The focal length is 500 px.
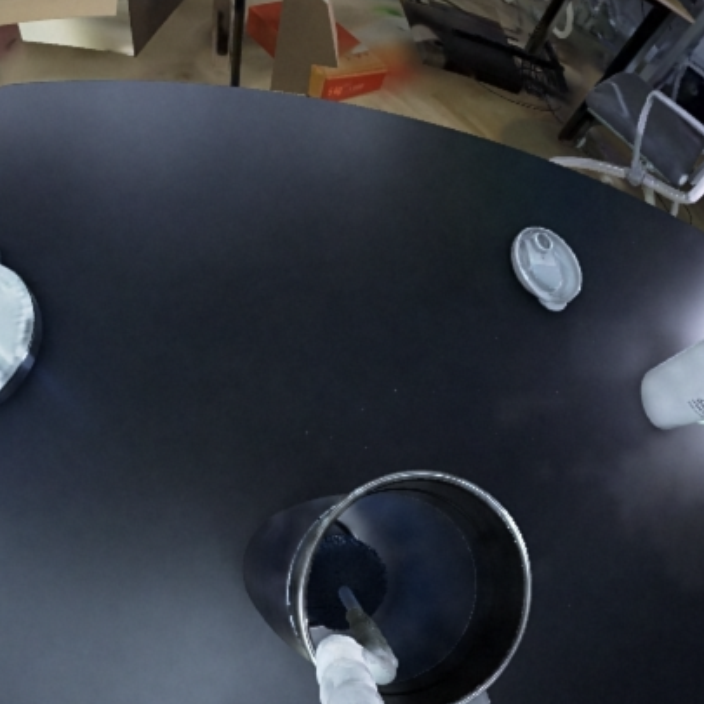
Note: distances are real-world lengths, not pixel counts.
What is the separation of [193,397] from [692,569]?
1.834ft

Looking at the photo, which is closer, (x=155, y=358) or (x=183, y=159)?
(x=155, y=358)

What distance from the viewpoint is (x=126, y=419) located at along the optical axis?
0.36 metres

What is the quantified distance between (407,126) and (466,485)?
50.5 centimetres

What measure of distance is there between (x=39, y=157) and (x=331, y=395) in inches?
15.43

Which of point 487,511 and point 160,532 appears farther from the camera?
point 160,532

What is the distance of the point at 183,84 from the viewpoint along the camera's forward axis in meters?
0.51

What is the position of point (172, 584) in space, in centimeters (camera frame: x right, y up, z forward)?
(-12.8, -16.9, 32.1)

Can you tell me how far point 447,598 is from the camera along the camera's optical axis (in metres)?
0.21

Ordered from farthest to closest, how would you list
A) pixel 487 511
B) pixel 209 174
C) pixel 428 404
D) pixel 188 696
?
pixel 209 174
pixel 428 404
pixel 188 696
pixel 487 511

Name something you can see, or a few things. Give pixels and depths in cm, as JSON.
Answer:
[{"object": "white mug", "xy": [666, 390], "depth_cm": 46.0}, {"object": "plastic lid", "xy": [546, 280], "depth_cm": 50.3}]

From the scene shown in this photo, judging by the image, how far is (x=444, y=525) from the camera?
0.21 metres

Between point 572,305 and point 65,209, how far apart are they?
0.53 metres

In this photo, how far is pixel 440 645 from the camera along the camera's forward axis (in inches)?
7.32

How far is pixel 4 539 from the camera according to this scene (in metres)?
0.30

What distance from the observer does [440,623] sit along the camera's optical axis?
0.20 metres

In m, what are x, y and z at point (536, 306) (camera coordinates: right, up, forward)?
(0.192, 0.050, 0.500)

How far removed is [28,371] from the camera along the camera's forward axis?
346 mm
